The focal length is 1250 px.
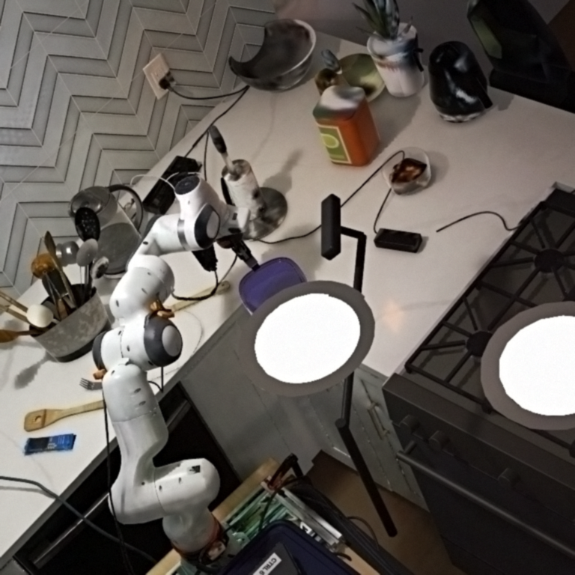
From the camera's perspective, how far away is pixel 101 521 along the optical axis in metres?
3.310

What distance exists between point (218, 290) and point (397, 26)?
90.2 cm

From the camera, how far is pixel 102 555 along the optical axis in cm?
336.5

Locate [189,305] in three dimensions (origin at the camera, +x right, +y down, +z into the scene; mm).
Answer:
(-265, 48, 3397)

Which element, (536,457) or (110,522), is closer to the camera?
(536,457)

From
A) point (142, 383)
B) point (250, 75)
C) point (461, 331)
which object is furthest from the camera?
point (250, 75)

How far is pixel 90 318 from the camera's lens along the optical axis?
10.969ft

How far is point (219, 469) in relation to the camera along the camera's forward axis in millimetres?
3596

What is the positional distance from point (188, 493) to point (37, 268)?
0.931m

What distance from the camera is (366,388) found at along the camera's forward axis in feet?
10.747

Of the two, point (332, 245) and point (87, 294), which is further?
point (87, 294)

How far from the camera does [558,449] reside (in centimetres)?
278.3

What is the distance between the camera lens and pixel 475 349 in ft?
9.847

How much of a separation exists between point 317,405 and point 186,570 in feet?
2.675

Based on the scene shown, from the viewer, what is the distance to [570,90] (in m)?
3.851

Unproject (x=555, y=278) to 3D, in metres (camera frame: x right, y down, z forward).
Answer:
(0.660, -0.023, 3.089)

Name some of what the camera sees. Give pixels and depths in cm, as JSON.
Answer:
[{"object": "blue packet", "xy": [64, 439], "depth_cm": 321.7}, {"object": "potted plant", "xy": [400, 63], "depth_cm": 356.5}, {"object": "power brick", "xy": [389, 237], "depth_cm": 330.0}, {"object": "black jug", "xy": [457, 103], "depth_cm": 346.9}, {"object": "glass dish", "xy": [406, 177], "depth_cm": 342.0}, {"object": "grey bowl", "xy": [279, 54], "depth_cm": 396.1}]

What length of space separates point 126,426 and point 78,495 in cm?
57.6
